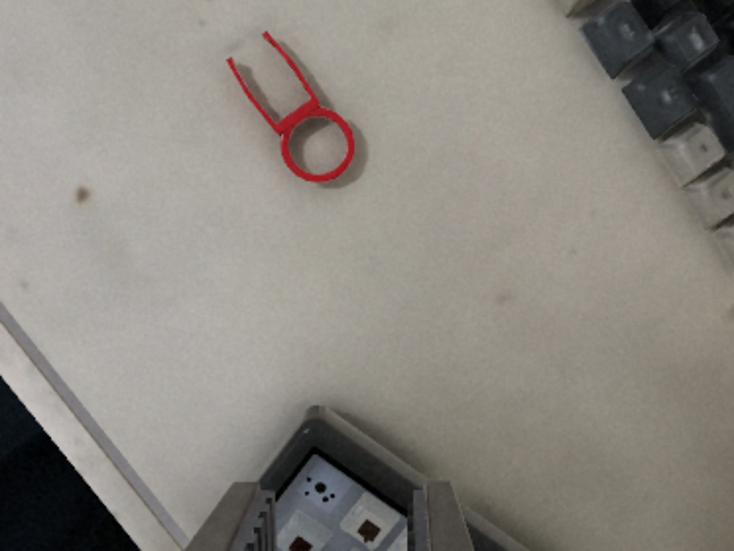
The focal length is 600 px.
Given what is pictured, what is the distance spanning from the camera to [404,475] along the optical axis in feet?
0.68

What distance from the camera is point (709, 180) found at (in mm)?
209

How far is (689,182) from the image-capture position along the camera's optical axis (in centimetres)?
21.0

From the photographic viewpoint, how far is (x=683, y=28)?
0.657 ft

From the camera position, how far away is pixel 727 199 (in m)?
0.21

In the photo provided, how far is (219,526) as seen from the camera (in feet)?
0.31

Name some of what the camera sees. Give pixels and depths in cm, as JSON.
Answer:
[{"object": "white switch", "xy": [368, 530], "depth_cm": 20.3}]

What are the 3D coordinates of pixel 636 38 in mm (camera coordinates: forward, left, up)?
(201, -96, 84)

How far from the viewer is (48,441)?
808mm

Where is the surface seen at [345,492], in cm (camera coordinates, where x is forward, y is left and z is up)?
(21.0, 0.6, -7.4)

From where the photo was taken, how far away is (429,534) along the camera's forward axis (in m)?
0.09
